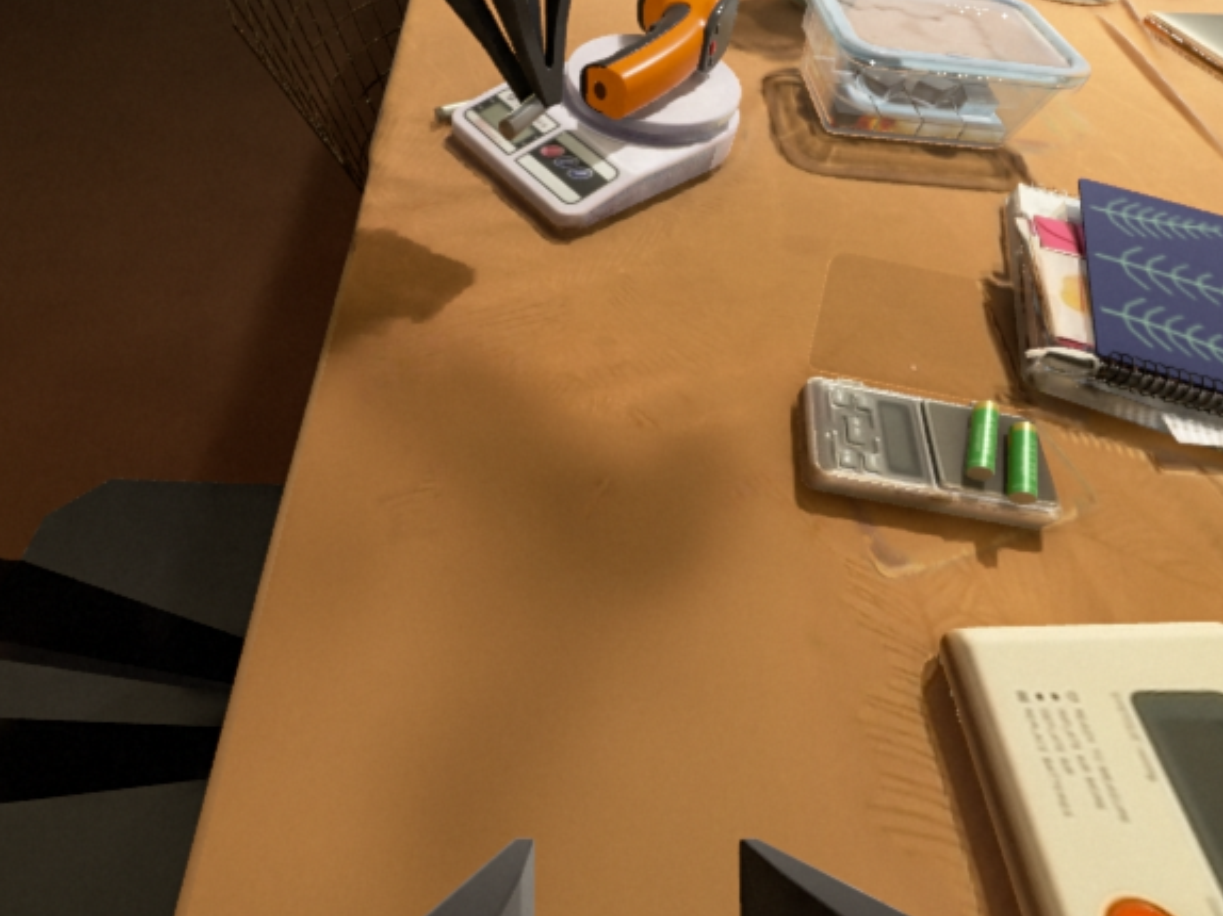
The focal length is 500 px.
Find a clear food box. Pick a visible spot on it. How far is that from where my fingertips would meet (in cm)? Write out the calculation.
Where the fingertips would meet: pixel (636, 884), depth ≈ 7.1 cm
Clear food box: pixel (968, 124), depth ≈ 39.6 cm
Ahead = object depth - fingertip depth = 39.6 - 7.1 = 32.5 cm
Right of the fingertips ≈ 29.9 cm
Down from the fingertips ≈ -33.1 cm
Total distance = √(ahead² + right² + down²) = √(32.5² + 29.9² + (-33.1)²) = 55.2 cm
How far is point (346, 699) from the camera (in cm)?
18.6
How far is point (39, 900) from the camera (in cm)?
51.2
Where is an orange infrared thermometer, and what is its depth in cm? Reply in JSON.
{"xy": [685, 13], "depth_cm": 33.5}
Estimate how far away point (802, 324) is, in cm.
30.2
